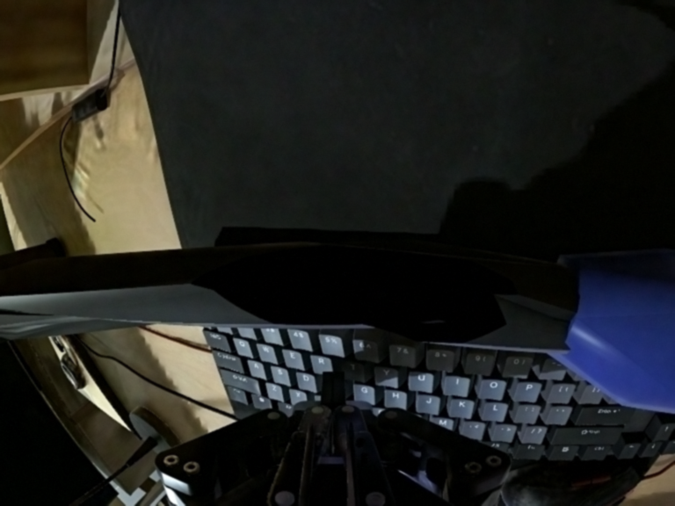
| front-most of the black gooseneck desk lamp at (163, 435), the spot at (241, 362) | spot at (241, 362) |
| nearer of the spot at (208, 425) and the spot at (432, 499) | spot at (432, 499) |
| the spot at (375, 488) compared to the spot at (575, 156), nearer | spot at (375, 488) |
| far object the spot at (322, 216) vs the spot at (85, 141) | spot at (85, 141) |
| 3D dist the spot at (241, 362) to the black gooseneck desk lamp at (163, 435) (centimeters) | 34 |
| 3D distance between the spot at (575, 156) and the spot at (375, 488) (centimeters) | 16 |
